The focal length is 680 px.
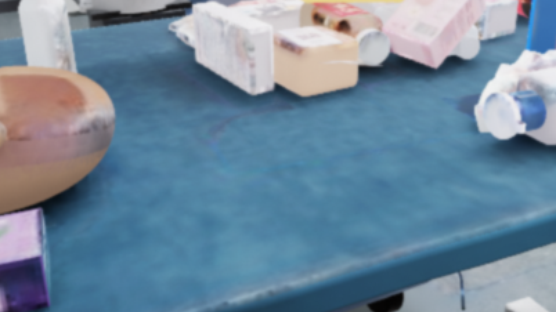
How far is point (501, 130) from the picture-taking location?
1.927 feet

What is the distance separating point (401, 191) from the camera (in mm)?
530

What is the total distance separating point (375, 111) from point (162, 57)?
319 mm

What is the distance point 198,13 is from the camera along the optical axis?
80.3 cm

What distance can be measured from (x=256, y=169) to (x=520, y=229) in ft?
0.68

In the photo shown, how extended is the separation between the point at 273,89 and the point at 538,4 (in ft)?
1.05

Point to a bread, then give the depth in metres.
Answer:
(318, 54), 0.705 metres

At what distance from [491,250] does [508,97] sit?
6.01 inches

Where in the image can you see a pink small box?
[446, 0]

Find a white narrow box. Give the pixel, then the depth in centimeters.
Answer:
[235,51], 73.8 centimeters

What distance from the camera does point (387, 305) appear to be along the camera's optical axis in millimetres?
1507

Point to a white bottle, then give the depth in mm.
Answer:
(542, 95), 583 mm

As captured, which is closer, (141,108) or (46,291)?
(46,291)

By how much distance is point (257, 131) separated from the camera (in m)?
0.64

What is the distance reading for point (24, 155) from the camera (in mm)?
466

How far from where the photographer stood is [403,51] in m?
0.81

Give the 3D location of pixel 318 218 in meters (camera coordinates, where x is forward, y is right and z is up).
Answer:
(0.494, 0.029, -0.045)

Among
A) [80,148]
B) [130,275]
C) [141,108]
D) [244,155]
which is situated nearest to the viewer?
[130,275]

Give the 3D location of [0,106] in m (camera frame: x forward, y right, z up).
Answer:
(0.478, -0.201, 0.036)

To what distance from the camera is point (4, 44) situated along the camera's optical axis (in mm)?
940

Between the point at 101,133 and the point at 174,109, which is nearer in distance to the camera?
the point at 101,133
